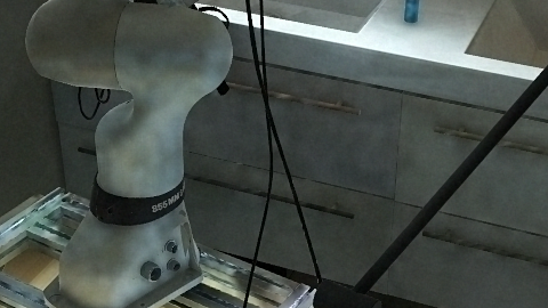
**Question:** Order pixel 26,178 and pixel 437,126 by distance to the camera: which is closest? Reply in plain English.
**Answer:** Pixel 437,126 is closer to the camera.

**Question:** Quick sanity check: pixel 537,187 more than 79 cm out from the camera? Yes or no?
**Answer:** yes

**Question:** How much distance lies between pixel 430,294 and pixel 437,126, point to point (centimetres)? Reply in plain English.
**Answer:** About 39 cm apart.

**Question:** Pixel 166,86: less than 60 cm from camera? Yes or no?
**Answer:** no

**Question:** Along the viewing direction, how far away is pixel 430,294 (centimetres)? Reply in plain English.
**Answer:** Maybe 200 cm.

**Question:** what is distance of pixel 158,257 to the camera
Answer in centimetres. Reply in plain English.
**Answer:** It's roughly 136 cm from the lens.

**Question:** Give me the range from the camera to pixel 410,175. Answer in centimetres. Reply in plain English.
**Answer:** Depth: 188 cm.

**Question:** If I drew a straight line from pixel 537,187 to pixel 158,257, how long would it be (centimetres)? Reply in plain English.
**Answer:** 76 cm

